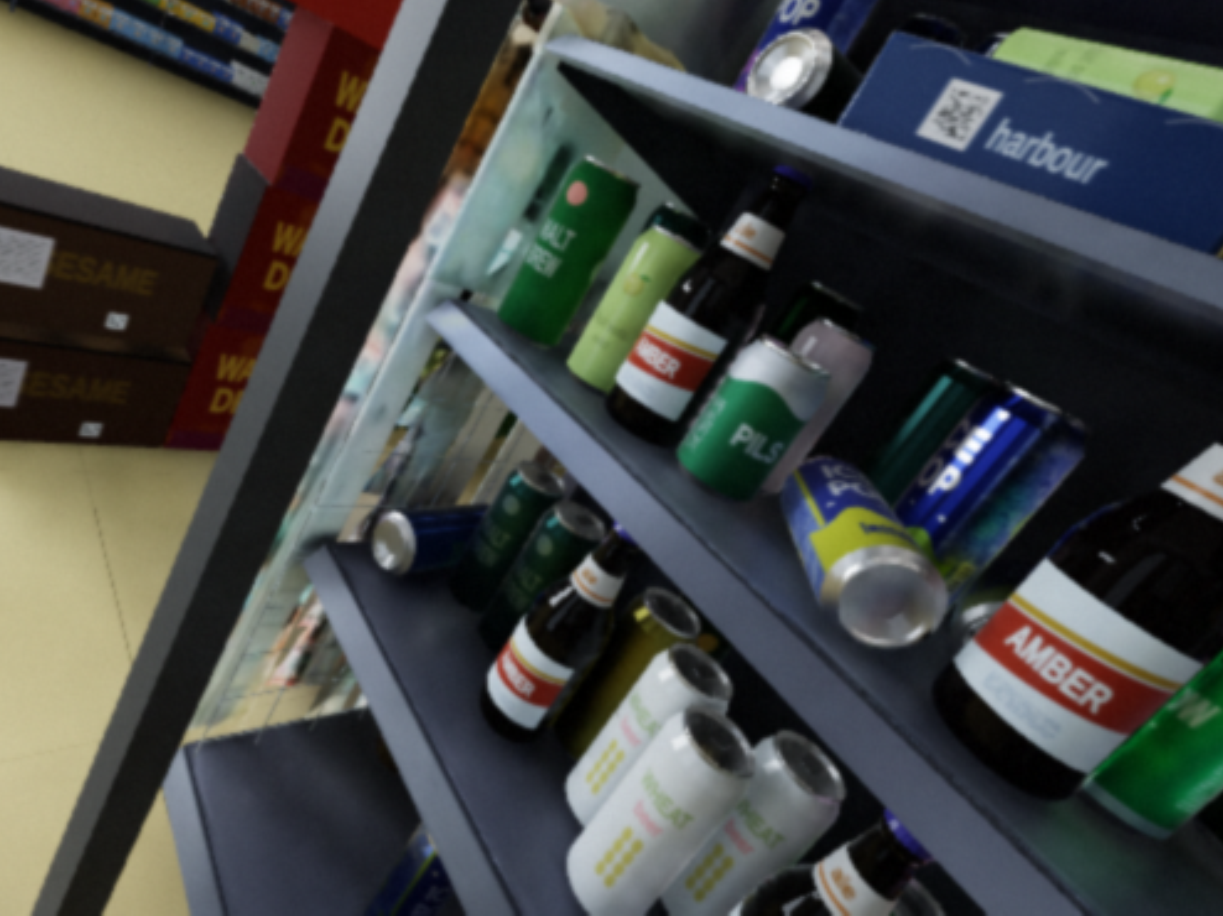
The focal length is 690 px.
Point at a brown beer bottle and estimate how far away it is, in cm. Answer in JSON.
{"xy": [1023, 701], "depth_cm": 32.7}
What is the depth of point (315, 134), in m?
1.373
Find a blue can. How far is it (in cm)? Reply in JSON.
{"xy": [1038, 449], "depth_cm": 42.3}
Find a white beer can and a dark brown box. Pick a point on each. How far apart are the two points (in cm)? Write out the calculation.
White beer can: pixel (632, 830), depth ≈ 47.8 cm
Dark brown box: pixel (16, 268), depth ≈ 125.4 cm
Difference in the image plane ≈ 112.8 cm
Depth difference = 125.4 - 47.8 = 77.6 cm
Total distance = sqrt(difference in the image plane^2 + depth difference^2) = sqrt(112.8^2 + 77.6^2) = 136.9 cm
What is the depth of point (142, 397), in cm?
146.5
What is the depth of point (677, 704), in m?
0.516
